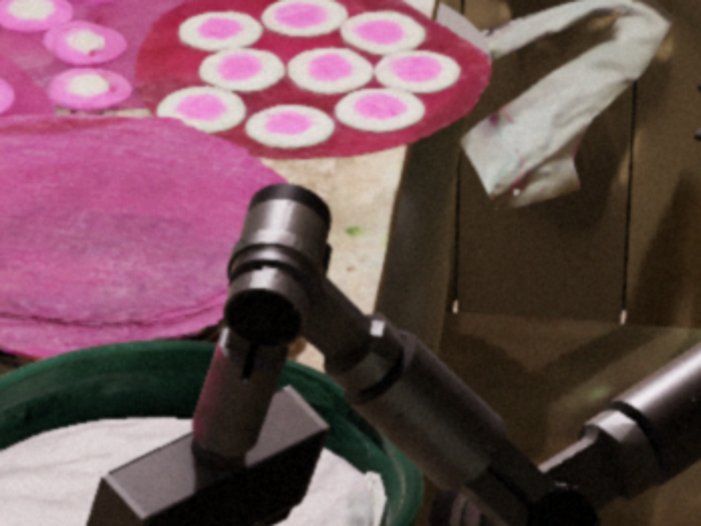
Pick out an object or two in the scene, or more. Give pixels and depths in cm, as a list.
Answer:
- dark pink sheet (291, 89): 376.8 cm

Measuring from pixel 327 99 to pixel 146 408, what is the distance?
0.72 metres

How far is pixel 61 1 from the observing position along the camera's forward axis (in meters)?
3.91

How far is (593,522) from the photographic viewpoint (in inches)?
100.79

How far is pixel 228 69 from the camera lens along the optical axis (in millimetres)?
3789

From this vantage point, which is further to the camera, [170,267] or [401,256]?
[401,256]

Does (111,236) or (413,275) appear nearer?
(111,236)

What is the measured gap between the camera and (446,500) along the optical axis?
8.566ft

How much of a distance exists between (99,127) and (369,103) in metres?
0.31

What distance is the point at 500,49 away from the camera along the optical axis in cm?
439.8

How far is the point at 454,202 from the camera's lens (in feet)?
16.20

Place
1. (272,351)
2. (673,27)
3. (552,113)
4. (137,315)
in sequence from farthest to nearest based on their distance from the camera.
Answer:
(673,27)
(552,113)
(137,315)
(272,351)

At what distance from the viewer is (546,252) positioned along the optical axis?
16.281ft

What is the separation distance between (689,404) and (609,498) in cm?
8.4

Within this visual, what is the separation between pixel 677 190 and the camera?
16.053 ft

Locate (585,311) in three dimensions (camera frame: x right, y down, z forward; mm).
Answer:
(299, 62, 5000)

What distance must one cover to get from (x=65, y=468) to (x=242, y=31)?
0.93 metres

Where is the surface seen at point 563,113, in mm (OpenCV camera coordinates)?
(232, -163, 4282)
